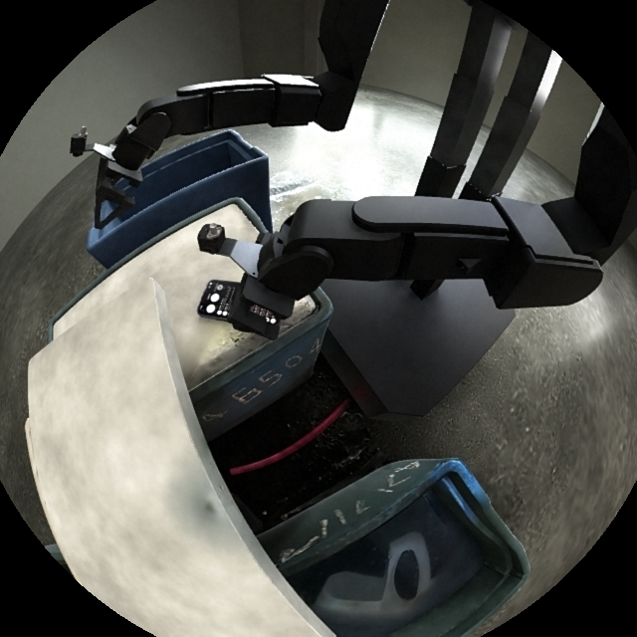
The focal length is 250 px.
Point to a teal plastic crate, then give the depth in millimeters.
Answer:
(242, 391), 378 millimeters

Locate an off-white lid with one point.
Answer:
(166, 526)

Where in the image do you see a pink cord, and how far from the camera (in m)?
(283, 452), 0.653 m

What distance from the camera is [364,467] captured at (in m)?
0.652

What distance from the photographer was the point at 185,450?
0.199 metres

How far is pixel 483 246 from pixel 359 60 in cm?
38.0

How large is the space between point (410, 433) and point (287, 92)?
2.993ft

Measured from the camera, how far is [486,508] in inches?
9.47

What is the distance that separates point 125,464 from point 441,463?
0.416m

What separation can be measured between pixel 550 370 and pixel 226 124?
4.775ft

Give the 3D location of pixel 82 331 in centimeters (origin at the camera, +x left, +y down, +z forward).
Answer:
(35.7, 2.0, 24.9)

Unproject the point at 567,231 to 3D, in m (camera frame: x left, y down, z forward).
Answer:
(-0.282, -0.099, 0.162)

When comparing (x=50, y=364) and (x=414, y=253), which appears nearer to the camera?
(x=414, y=253)

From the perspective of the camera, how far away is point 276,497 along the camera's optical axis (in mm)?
603

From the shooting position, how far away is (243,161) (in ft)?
2.381

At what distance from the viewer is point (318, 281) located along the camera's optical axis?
0.775 ft

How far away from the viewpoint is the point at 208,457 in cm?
21.6

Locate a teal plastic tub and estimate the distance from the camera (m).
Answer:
[294, 554], 0.234 m

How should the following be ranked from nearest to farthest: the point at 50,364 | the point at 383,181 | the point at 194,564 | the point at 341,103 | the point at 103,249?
the point at 194,564, the point at 50,364, the point at 341,103, the point at 103,249, the point at 383,181

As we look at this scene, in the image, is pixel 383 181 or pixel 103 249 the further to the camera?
pixel 383 181

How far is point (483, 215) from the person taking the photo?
0.179 metres
